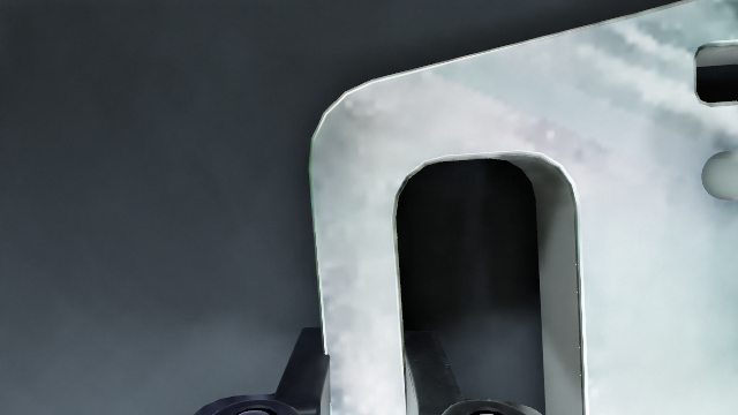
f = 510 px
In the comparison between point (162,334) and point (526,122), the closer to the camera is point (526,122).
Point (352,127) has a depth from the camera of 0.08 m.
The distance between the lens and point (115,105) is 0.11 m.
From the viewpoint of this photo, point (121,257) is 0.11 m away.
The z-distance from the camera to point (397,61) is 0.11 m.
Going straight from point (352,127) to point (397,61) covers 0.03 m.
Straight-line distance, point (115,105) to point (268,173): 0.04 m.
